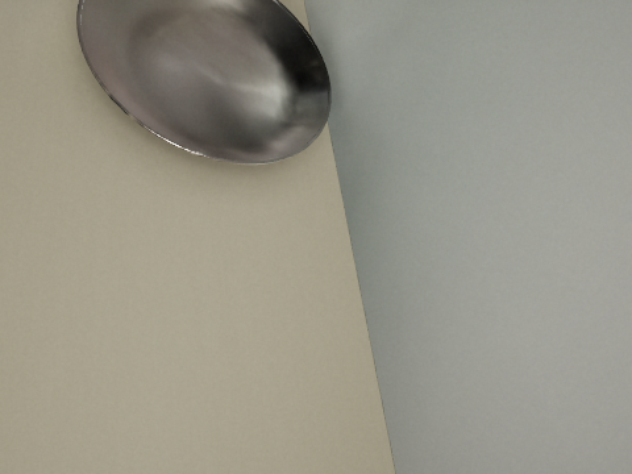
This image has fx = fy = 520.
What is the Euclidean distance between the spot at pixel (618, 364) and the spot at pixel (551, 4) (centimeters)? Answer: 17.5
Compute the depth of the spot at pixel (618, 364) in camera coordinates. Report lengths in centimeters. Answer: 22.0
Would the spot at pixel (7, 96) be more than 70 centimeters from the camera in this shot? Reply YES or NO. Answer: NO
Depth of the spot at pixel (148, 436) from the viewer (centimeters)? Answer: 27.8
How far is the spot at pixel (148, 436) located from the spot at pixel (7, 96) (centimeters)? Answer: 22.2
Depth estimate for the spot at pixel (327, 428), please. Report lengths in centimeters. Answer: 32.9
